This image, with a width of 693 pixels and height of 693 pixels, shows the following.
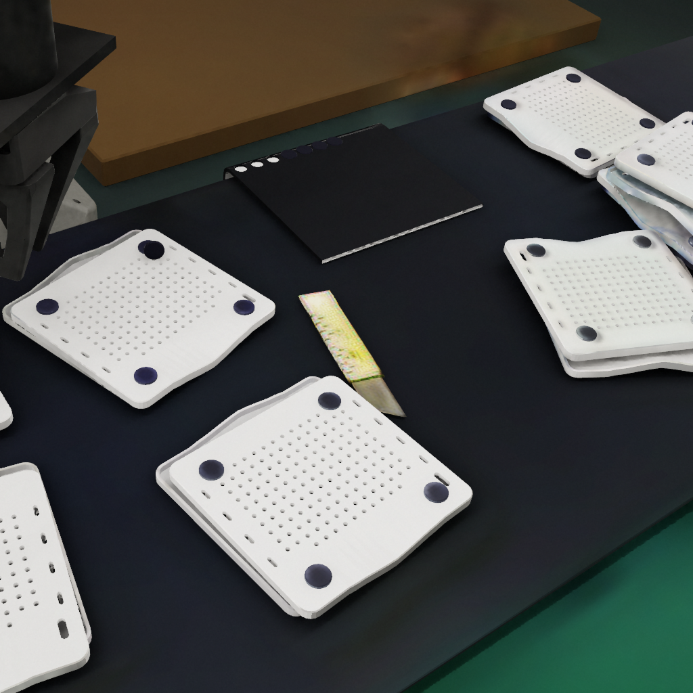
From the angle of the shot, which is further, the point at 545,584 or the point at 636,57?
the point at 636,57

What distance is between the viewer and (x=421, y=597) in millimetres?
431

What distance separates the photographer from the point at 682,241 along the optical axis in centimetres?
62.2

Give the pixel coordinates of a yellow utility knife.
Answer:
(337, 335)

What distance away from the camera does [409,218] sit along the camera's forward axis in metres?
0.632

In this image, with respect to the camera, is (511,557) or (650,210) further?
(650,210)

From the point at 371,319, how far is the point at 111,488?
18.1 centimetres

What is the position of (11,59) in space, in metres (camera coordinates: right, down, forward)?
(-0.130, -0.111, 0.384)

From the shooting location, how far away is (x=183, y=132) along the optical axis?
1955 millimetres

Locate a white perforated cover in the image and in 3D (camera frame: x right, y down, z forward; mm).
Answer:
(597, 279), at (148, -39, 583)

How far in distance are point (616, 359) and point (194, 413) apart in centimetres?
23.4

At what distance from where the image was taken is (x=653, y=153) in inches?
25.21

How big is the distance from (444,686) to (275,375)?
184mm

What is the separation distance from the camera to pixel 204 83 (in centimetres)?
210.5

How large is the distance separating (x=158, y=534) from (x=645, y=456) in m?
0.246

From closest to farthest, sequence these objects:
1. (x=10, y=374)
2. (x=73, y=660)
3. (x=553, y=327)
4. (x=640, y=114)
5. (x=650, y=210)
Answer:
(x=73, y=660)
(x=10, y=374)
(x=553, y=327)
(x=650, y=210)
(x=640, y=114)

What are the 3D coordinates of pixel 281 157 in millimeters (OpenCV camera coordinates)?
(-44, -128, 671)

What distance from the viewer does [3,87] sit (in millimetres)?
389

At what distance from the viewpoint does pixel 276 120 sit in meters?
2.062
